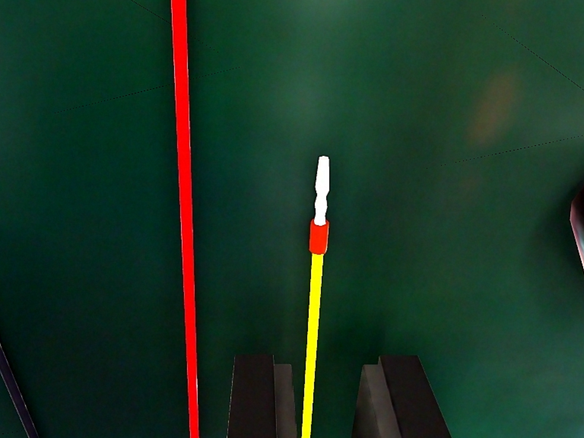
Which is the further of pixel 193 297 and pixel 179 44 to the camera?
pixel 193 297

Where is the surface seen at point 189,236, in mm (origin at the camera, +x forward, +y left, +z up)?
(86, 18, -3)

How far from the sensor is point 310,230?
8.8 cm

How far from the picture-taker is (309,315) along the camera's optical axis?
9.8 cm

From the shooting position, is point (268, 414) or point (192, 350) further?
point (192, 350)

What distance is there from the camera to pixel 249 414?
0.077 metres

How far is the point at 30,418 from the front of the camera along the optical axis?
110 mm

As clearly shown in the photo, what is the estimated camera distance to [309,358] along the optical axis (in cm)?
10.3

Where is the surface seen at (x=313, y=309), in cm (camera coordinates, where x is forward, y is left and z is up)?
(9.6, -0.4, -1.7)

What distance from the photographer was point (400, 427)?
0.252 ft

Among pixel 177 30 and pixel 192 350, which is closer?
pixel 177 30

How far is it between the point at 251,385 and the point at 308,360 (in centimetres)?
2.4

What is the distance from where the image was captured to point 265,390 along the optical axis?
81mm

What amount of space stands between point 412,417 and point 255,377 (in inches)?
0.97

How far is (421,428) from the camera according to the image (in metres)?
0.077

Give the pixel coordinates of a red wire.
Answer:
[188,268]

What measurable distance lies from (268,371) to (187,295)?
0.068ft

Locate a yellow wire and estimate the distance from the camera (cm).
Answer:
(317, 252), 8.9 cm

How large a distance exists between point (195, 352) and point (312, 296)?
1.07 inches
